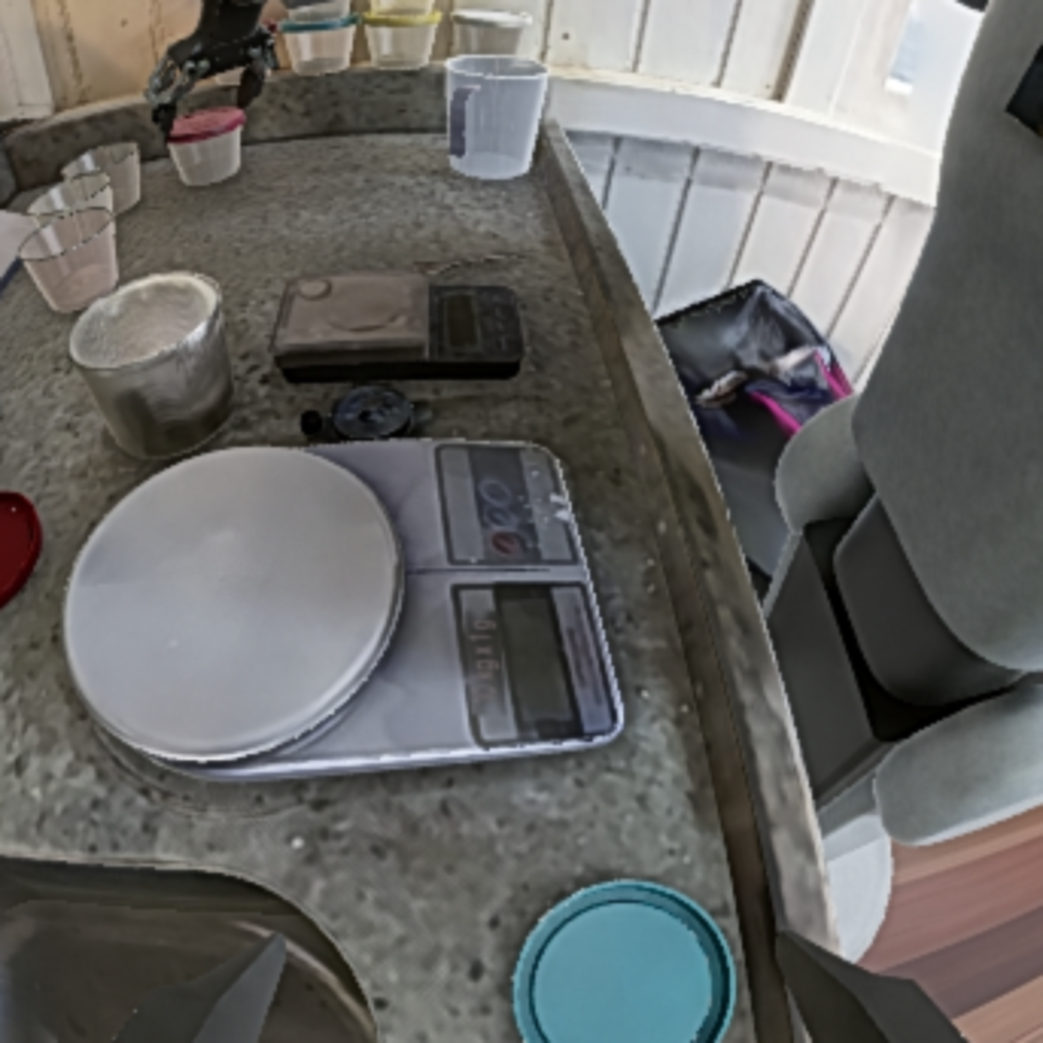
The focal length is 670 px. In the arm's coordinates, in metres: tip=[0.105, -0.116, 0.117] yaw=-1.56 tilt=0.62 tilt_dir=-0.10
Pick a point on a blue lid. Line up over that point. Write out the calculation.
Blue lid: at (627, 947)
Spot straight below the gripper: (498, 943)
Offset right in the image ≈ 0.046 m
Offset up in the image ≈ -0.002 m
Image right, in the arm's axes = (cos(yaw), sin(yaw)) = (cos(-1.56), sin(-1.56)) = (0.011, -1.000)
Image up, in the arm's axes = (-sin(yaw), cos(yaw)) = (1.000, 0.011)
Move = offset right × image right + offset up × image up = 0.046 × (0.011, -1.000) + (-0.002) × (1.000, 0.011) = (-0.001, -0.046) m
Target = tip + move = (0.105, -0.116) + (-0.001, -0.046) = (0.104, -0.162) m
Length of the move = √((-0.001)² + (-0.046)²) = 0.046 m
Lined up before moving (within 0.02 m)? 0.046 ≥ 0.02, so no
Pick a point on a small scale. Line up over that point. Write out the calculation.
Small scale: at (348, 336)
Spot straight below the gripper: (498, 943)
Offset right in the image ≈ -0.087 m
Offset up in the image ≈ 0.291 m
Image right, in the arm's axes = (cos(yaw), sin(yaw)) = (cos(-1.56), sin(-1.56)) = (0.011, -1.000)
Image up, in the arm's axes = (-sin(yaw), cos(yaw)) = (1.000, 0.011)
Move = offset right × image right + offset up × image up = -0.087 × (0.011, -1.000) + 0.291 × (1.000, 0.011) = (0.290, 0.090) m
Target = tip + move = (0.105, -0.116) + (0.290, 0.090) = (0.395, -0.026) m
Length of the move = √(0.290² + 0.090²) = 0.304 m
Lined up before moving (within 0.02 m)? 0.304 ≥ 0.02, so no
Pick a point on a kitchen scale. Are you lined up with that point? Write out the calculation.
Kitchen scale: at (412, 585)
Spot straight below the gripper: (498, 943)
Offset right in the image ≈ -0.038 m
Offset up in the image ≈ 0.135 m
Image right, in the arm's axes = (cos(yaw), sin(yaw)) = (cos(-1.56), sin(-1.56)) = (0.011, -1.000)
Image up, in the arm's axes = (-sin(yaw), cos(yaw)) = (1.000, 0.011)
Move = offset right × image right + offset up × image up = -0.038 × (0.011, -1.000) + 0.135 × (1.000, 0.011) = (0.135, 0.039) m
Target = tip + move = (0.105, -0.116) + (0.135, 0.039) = (0.240, -0.077) m
Length of the move = √(0.135² + 0.039²) = 0.141 m
Lined up (within 0.02 m)? 0.141 ≥ 0.02, so no
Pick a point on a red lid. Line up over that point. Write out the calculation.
Red lid: at (4, 557)
Spot straight below the gripper: (498, 943)
Offset right in the image ≈ -0.257 m
Offset up in the image ≈ 0.155 m
Image right, in the arm's axes = (cos(yaw), sin(yaw)) = (cos(-1.56), sin(-1.56)) = (0.011, -1.000)
Image up, in the arm's axes = (-sin(yaw), cos(yaw)) = (1.000, 0.011)
Move = offset right × image right + offset up × image up = -0.257 × (0.011, -1.000) + 0.155 × (1.000, 0.011) = (0.152, 0.259) m
Target = tip + move = (0.105, -0.116) + (0.152, 0.259) = (0.257, 0.143) m
Length of the move = √(0.152² + 0.259²) = 0.300 m
Lined up before moving (within 0.02 m)? 0.300 ≥ 0.02, so no
